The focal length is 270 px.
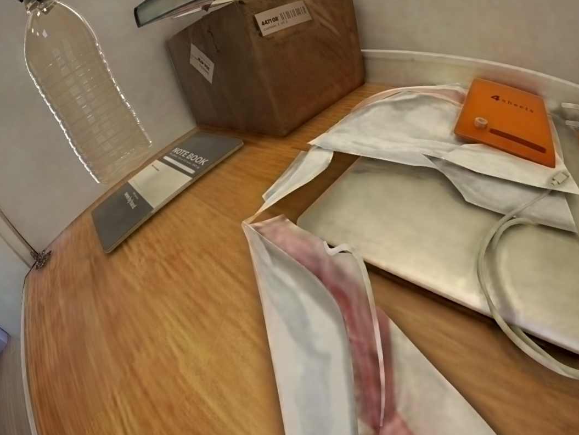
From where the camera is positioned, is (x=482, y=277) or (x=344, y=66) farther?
(x=344, y=66)

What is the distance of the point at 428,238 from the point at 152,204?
0.264 metres

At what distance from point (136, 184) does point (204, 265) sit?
8.07 inches

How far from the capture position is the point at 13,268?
0.241 meters

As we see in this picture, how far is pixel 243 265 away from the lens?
18.3cm

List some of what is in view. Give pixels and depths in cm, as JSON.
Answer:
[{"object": "clear bottle", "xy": [91, 120], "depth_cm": 15.7}, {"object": "grey notebook", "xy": [115, 208], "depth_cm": 28.6}, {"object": "white cloth", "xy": [330, 349], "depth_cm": 9.1}, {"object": "orange box", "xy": [494, 121], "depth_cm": 17.9}, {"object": "brown box", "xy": [313, 43], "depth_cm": 27.7}]

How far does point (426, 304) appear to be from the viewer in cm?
12.7

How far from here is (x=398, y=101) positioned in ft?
0.724

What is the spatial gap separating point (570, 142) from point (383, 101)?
21.6 cm

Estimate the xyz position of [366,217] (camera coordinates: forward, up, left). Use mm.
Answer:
(165, 0, -49)

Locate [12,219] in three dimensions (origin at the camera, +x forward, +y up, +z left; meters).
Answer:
(0.241, -0.008, 0.410)

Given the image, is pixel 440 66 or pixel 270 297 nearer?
pixel 270 297

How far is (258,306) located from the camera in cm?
15.6

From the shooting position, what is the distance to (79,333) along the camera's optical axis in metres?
0.167

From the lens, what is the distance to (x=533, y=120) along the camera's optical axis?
0.169 meters

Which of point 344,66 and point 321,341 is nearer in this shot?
point 321,341

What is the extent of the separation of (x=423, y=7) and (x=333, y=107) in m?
0.205

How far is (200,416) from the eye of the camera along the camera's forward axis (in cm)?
11.1
